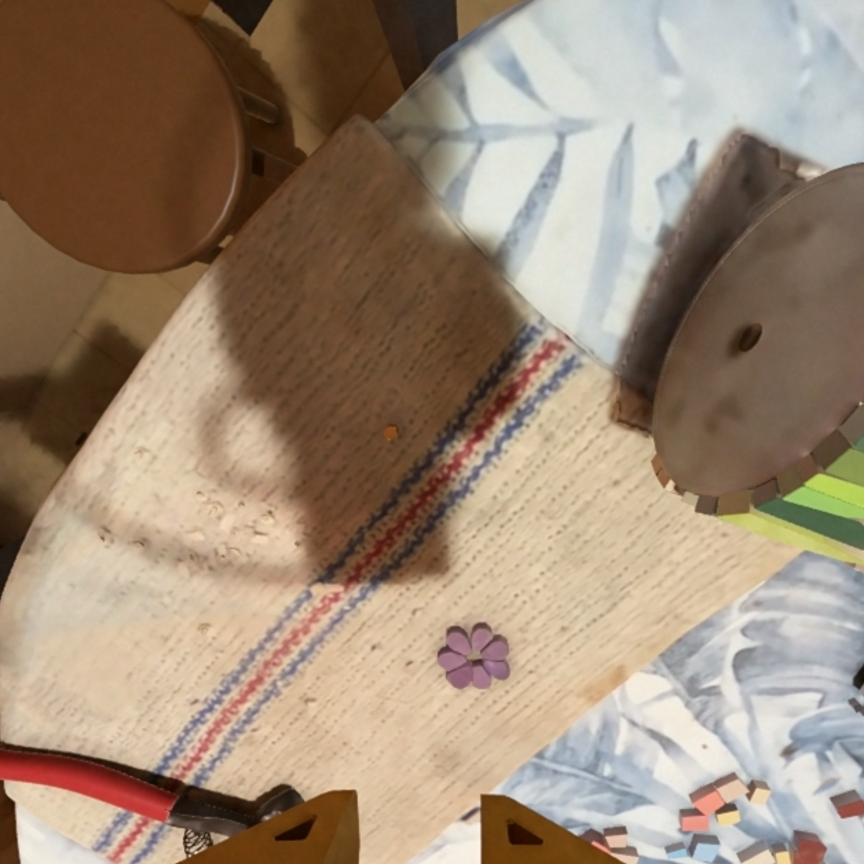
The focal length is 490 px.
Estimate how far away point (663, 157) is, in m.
0.184
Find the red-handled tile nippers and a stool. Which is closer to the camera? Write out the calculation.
Red-handled tile nippers: at (52, 765), depth ≈ 25.5 cm
Stool: at (123, 147), depth ≈ 48.7 cm
Compare the depths: 25.5 < 48.7
Answer: red-handled tile nippers
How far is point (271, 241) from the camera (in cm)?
19.0
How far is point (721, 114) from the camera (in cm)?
18.0
